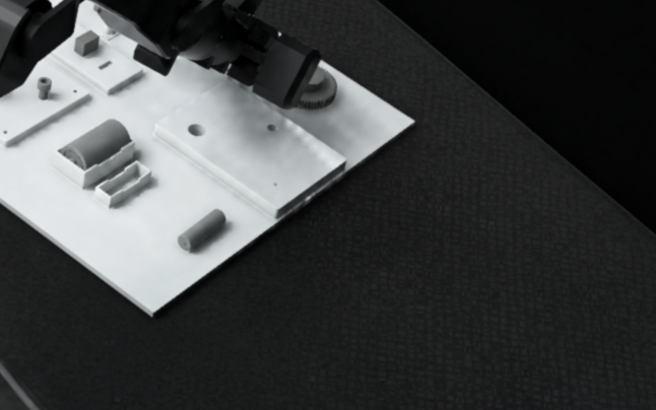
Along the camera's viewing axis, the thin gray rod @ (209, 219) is 157 centimeters out.
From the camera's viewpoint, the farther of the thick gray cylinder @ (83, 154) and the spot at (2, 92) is the thick gray cylinder @ (83, 154).
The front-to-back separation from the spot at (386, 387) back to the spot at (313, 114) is 23 centimeters.
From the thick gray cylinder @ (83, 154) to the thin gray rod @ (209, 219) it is 13 centimeters.
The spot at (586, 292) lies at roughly 163 centimeters from the camera.
